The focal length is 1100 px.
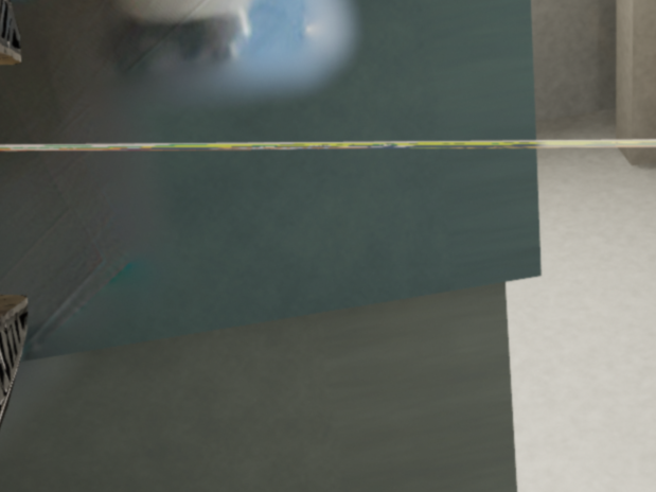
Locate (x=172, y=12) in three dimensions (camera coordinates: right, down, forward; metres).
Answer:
(-0.225, -0.337, 1.586)

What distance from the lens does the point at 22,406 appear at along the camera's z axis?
6.464 feet

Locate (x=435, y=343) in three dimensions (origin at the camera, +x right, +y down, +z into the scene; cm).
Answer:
(19.3, 17.4, 199.4)

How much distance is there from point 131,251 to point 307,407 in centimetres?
47.2

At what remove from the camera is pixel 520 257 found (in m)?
1.867

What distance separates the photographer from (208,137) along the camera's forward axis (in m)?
1.694

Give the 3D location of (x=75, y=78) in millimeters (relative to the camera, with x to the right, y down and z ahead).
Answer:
(-370, -245, 1625)

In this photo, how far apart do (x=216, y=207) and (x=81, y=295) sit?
0.892 feet

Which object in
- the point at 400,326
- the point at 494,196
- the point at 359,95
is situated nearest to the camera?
the point at 359,95

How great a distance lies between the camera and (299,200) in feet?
5.798

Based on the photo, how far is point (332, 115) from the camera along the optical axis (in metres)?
1.695

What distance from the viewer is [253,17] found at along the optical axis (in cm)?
160.2

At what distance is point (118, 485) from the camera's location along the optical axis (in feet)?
6.838

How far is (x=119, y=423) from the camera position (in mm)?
2011

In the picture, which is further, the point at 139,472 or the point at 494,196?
the point at 139,472

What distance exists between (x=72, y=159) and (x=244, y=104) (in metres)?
0.275

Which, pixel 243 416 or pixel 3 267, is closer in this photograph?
pixel 3 267

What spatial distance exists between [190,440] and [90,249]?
46.1 centimetres

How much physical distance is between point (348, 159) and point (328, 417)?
55.2 cm

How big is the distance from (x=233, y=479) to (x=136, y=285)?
0.492m

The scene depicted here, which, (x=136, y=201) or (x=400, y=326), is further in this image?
(x=400, y=326)

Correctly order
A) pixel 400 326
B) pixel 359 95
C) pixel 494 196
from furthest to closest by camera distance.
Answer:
1. pixel 400 326
2. pixel 494 196
3. pixel 359 95

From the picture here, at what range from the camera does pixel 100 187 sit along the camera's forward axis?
1720 mm
